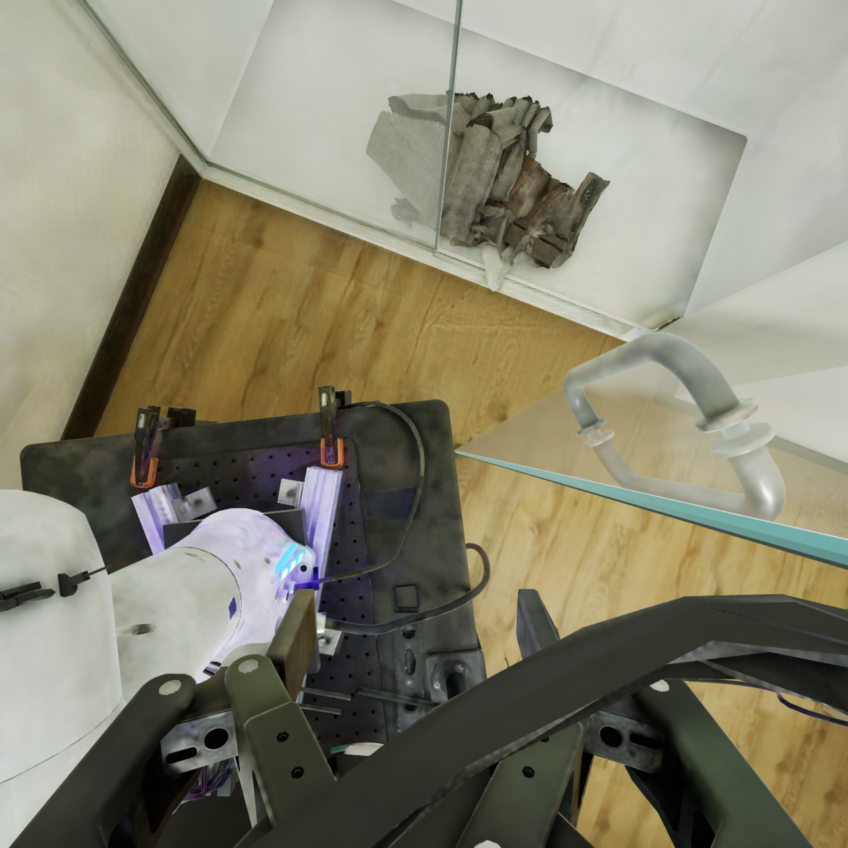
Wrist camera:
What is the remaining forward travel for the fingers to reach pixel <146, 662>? 12.1 centimeters.
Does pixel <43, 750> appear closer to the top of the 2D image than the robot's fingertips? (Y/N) N.
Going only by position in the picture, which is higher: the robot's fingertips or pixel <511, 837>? The robot's fingertips.
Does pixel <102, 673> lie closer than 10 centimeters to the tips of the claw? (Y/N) N.
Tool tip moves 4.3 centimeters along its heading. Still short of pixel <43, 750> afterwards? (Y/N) N.
